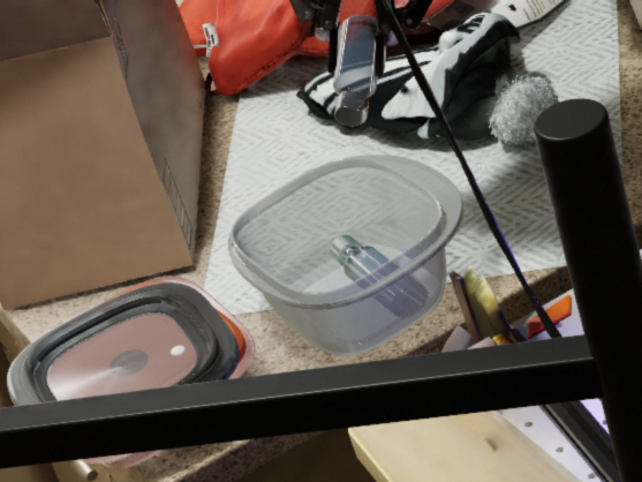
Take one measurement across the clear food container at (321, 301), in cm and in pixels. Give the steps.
Physical size ≈ 17.7 cm
Opposite edges: (270, 306), (453, 184)
Size in the image = √((453 − 270)² + (306 − 184)²) = 220 px
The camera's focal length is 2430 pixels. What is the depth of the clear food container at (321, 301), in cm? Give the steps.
Depth = focal length × physical size / size in the image = 2430 × 17.7 / 220 = 195.5 cm
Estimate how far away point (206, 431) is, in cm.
125.8
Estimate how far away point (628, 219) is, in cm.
114.3
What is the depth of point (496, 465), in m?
1.731
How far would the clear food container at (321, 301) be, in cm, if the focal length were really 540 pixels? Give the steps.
Depth = focal length × physical size / size in the image = 540 × 17.7 / 220 = 43.4 cm
